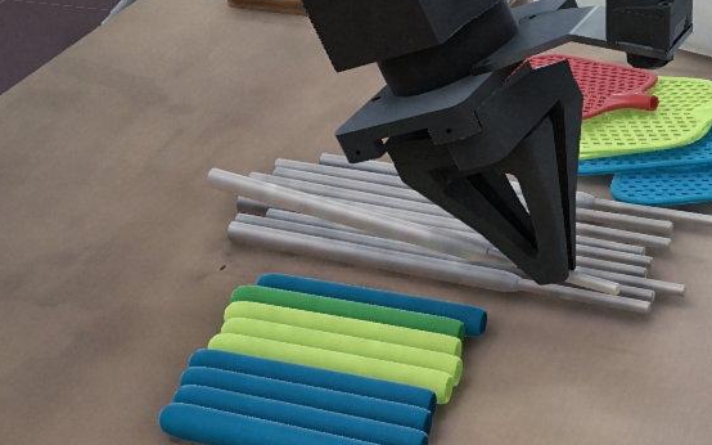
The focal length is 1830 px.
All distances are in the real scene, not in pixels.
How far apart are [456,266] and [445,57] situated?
0.441 ft

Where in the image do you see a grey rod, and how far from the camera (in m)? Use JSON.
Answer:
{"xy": [393, 224], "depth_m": 0.782}

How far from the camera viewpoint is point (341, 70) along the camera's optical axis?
0.705 metres

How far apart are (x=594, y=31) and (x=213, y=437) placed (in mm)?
207

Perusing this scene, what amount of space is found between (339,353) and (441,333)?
0.149 feet

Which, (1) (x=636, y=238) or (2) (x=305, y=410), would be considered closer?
(2) (x=305, y=410)

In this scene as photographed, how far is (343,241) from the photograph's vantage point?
82.7 centimetres

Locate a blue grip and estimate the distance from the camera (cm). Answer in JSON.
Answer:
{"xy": [215, 422], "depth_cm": 68.6}

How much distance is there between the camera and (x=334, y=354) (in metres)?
0.725

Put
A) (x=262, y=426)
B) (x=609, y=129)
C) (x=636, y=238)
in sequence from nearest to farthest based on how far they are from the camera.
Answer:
(x=262, y=426) → (x=636, y=238) → (x=609, y=129)

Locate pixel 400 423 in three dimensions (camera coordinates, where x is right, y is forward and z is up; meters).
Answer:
(0.017, 0.687, -0.076)

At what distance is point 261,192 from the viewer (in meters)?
0.811

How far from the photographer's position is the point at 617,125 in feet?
3.025

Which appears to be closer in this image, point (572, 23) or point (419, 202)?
point (572, 23)

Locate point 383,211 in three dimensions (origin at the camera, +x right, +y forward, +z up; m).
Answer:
(0.013, 0.850, 0.005)

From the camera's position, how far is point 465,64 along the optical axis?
69.5 centimetres

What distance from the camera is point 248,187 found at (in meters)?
0.815

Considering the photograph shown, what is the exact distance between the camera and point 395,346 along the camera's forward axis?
73.0cm

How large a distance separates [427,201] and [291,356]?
15.9cm
